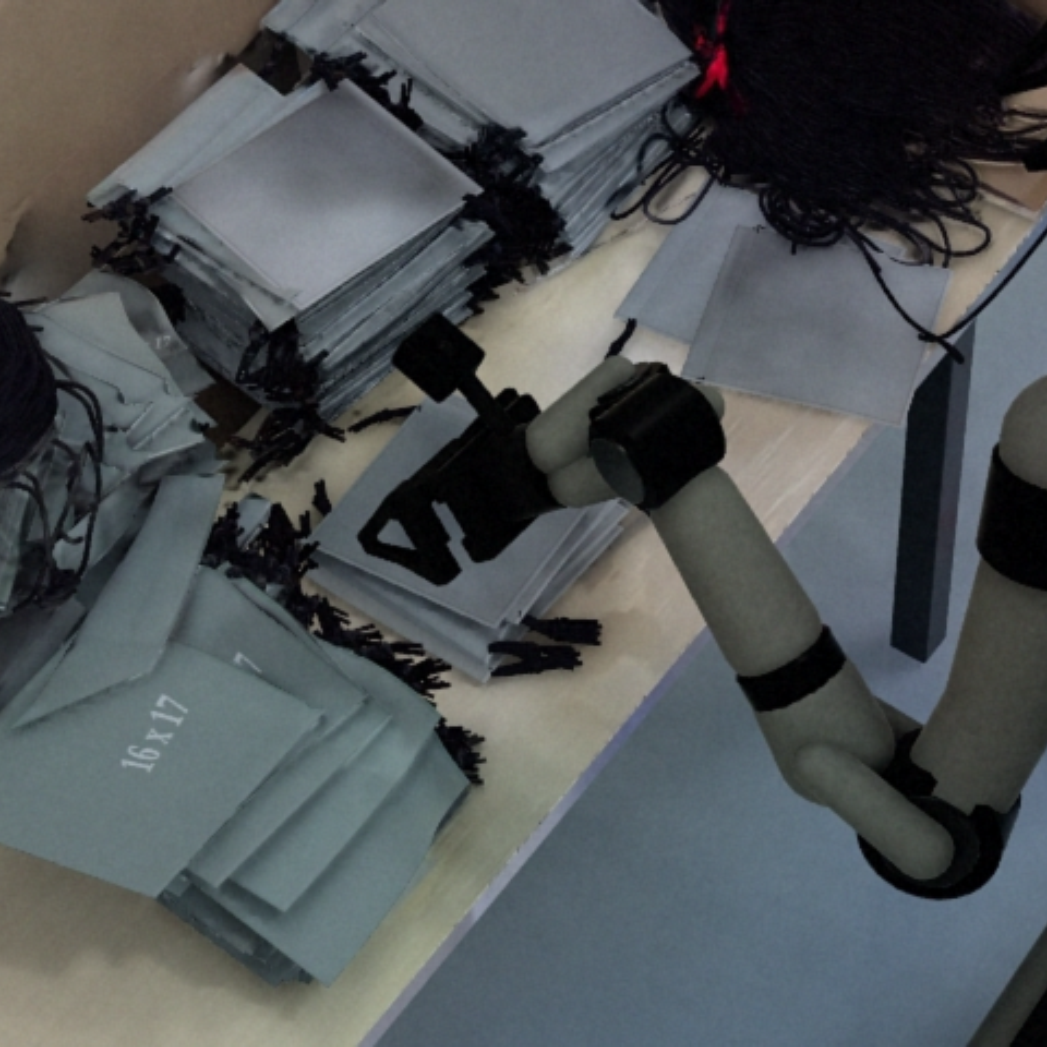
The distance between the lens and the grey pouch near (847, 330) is 8.6 ft.
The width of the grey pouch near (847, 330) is 0.6 ft.
